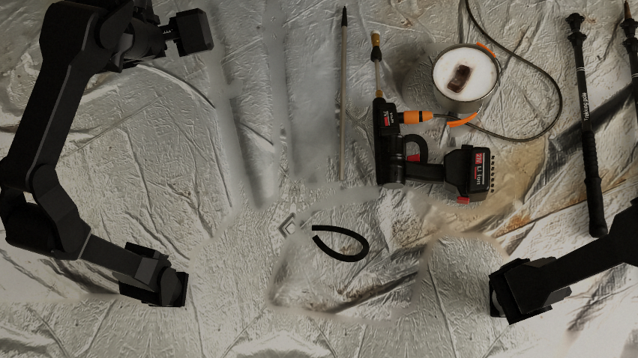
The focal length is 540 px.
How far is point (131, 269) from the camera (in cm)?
84.0
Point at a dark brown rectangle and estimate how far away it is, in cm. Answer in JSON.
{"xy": [459, 79], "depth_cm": 102.4}
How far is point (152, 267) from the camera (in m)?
0.876
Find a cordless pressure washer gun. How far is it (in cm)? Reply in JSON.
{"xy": [469, 163], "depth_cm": 96.5}
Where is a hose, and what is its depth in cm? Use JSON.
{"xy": [561, 104], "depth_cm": 104.6}
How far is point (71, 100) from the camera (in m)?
0.635
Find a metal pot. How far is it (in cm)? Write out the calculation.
Position in the image: (474, 58)
Opposite edges: (452, 45), (480, 110)
Apparent size = √((480 - 452)² + (110 - 45)²) = 71 px
Physical size ≈ 14.0 cm
Distance from the camera = focal length × physical size / apparent size = 540 × 14.0 / 71 = 106.5 cm
